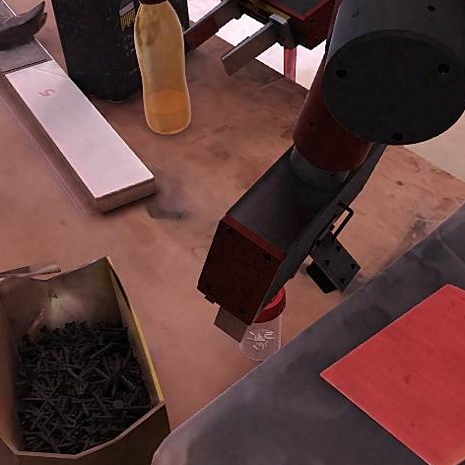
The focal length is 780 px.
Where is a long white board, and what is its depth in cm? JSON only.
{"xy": [101, 162], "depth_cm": 81.5}
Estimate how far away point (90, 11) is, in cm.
86.5
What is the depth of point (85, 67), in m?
0.927
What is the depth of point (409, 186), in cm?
78.7
